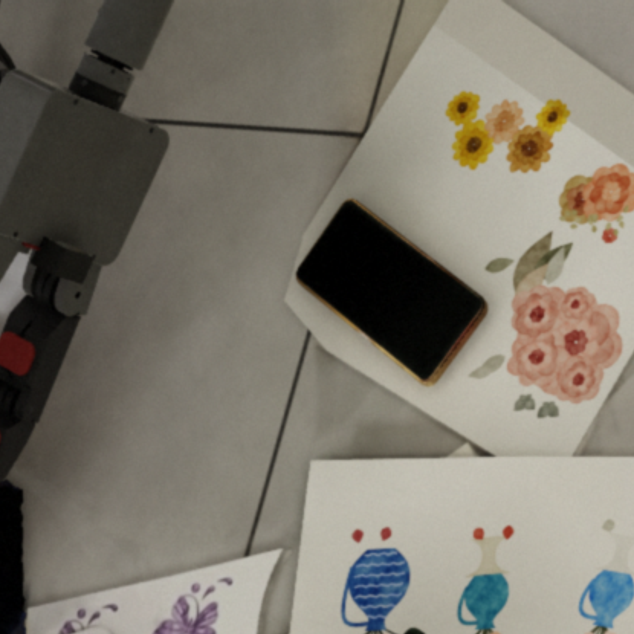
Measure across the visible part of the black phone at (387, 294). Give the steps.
Real size ≈ 7.7 cm
Edge pixels: (358, 332), (422, 250)
Size in pixels = √((422 − 358)² + (332 − 250)²) = 104 px
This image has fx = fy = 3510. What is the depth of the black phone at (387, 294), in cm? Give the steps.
Depth = focal length × real size / size in pixels = 3510 × 7.7 / 104 = 259.9 cm
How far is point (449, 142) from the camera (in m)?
2.641
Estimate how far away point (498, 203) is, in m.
2.598
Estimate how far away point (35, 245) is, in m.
2.585
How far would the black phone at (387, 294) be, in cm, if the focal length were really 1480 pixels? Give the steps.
Depth = focal length × real size / size in pixels = 1480 × 7.7 / 104 = 109.6 cm
